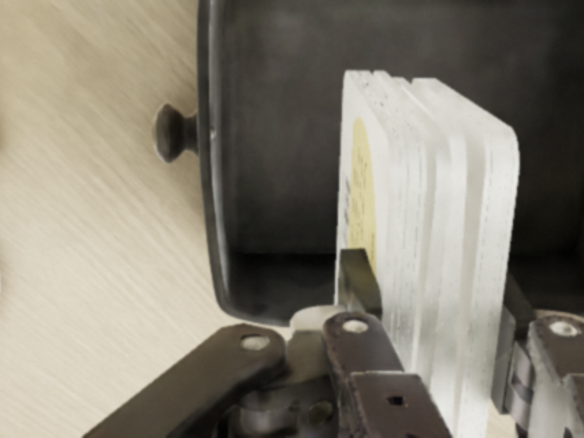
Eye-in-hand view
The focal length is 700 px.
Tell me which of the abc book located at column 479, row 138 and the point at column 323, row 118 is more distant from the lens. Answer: the point at column 323, row 118
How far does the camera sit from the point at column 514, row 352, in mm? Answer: around 134 millimeters
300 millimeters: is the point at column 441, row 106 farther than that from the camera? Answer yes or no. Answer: no
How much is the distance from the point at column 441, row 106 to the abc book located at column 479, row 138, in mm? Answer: around 40 millimeters
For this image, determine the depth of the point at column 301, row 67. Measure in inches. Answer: around 11.6 inches
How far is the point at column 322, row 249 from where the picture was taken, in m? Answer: around 0.316 meters
